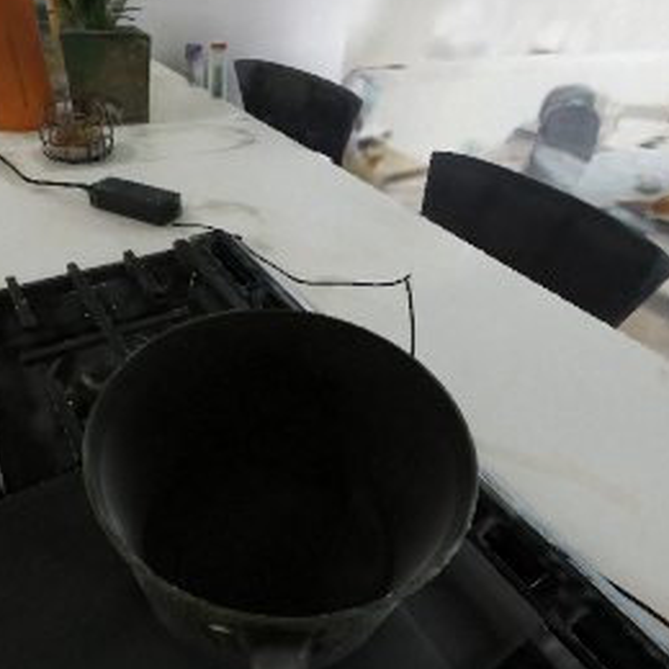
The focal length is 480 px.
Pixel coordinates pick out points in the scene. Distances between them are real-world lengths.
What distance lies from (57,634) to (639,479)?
435 mm

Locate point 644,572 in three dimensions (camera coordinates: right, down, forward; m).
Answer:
(0.205, 0.171, 0.351)

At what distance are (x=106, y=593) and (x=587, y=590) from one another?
0.939 feet

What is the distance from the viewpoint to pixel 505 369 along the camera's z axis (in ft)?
1.658

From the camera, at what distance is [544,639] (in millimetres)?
268

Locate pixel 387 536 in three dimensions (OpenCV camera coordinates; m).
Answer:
(0.025, 0.125, 0.281)

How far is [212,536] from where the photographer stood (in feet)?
0.893

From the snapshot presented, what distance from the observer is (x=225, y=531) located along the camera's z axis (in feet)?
0.906

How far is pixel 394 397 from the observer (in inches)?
10.57

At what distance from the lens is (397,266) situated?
0.637m

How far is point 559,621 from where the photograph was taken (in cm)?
28.5

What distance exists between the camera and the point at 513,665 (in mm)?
264
